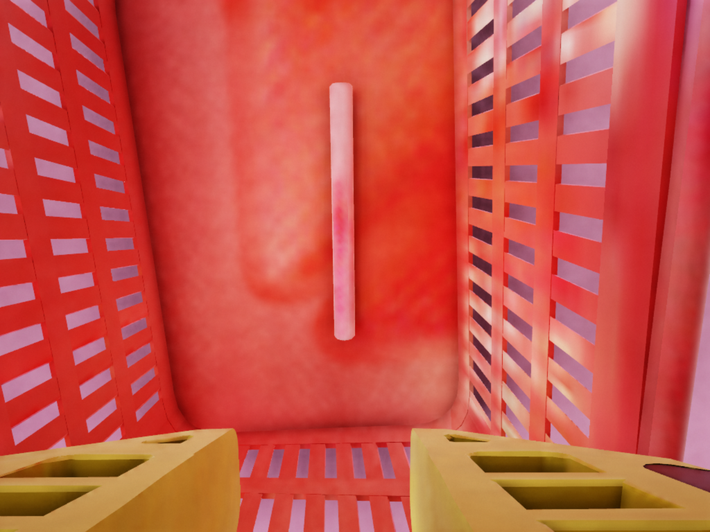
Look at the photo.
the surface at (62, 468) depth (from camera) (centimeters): 5.3
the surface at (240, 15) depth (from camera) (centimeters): 15.4
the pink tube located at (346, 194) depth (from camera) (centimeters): 15.6
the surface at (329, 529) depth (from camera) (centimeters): 19.4
